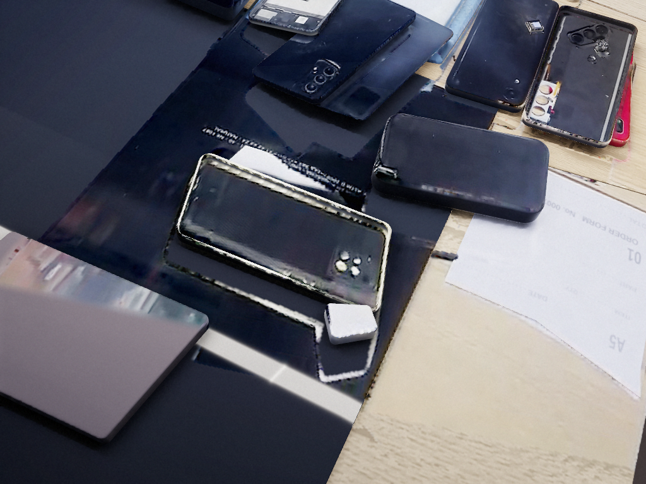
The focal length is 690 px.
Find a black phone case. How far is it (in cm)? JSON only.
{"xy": [592, 96], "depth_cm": 64.8}
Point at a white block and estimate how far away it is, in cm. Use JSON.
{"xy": [363, 327], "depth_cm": 50.3}
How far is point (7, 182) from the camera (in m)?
0.561
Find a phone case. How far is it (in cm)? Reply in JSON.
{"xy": [239, 198], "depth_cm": 55.9}
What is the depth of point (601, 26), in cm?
69.7
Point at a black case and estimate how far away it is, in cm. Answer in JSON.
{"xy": [475, 169], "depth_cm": 57.8}
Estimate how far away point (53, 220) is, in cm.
54.6
